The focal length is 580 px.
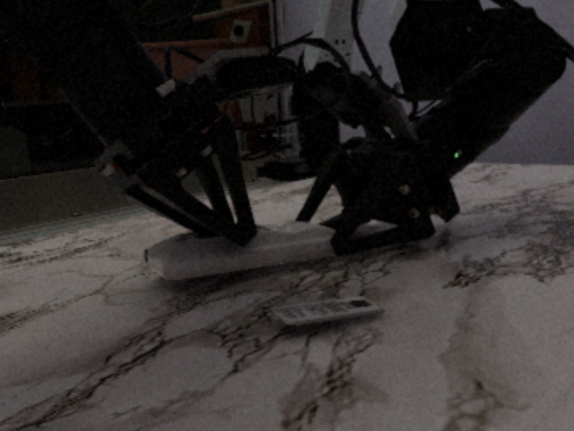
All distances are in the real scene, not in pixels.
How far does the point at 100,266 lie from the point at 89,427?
0.771 feet

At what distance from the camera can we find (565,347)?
0.254 metres

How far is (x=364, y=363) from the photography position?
25.1cm

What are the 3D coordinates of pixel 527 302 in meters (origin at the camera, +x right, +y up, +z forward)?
(0.129, -0.047, 0.309)

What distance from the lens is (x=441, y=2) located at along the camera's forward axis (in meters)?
0.511

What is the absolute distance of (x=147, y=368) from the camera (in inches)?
10.21

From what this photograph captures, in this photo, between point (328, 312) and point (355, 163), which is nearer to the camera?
point (328, 312)

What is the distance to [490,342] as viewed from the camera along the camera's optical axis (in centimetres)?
26.4

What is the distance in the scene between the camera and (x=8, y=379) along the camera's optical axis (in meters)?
0.257

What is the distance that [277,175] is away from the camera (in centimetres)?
86.7

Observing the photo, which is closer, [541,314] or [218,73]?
[541,314]

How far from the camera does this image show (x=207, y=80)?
0.332 metres

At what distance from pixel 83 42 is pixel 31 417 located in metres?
0.204

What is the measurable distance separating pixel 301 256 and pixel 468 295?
0.121m

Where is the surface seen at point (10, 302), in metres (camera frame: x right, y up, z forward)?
(-0.176, -0.056, 0.363)

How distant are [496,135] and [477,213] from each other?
0.259ft

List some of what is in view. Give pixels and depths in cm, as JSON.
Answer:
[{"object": "white rounded rectangular case", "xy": [205, 256], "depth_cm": 36.9}]

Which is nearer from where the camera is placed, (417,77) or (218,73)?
(218,73)
